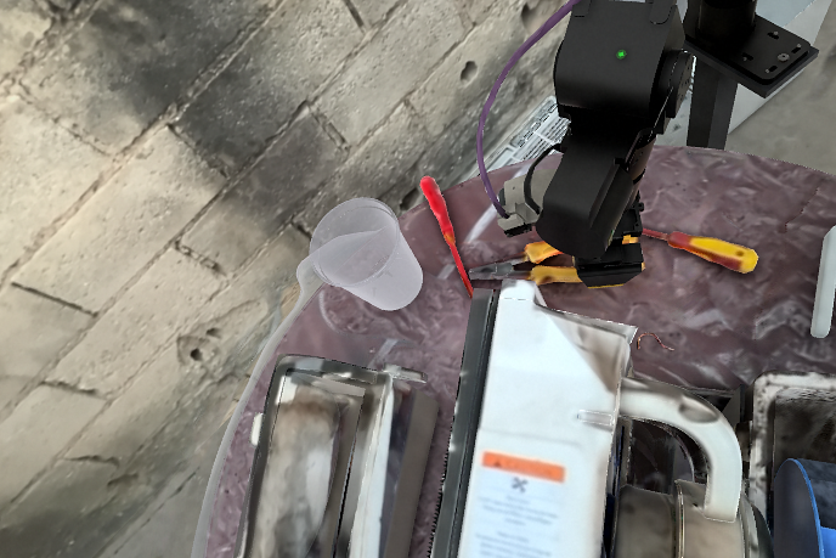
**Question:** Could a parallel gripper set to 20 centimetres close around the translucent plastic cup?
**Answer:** Yep.

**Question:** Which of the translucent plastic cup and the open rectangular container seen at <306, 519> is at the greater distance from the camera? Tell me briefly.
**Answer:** The translucent plastic cup is deeper.

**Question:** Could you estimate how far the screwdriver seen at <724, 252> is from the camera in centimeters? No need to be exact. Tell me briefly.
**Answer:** It's about 61 centimetres away.

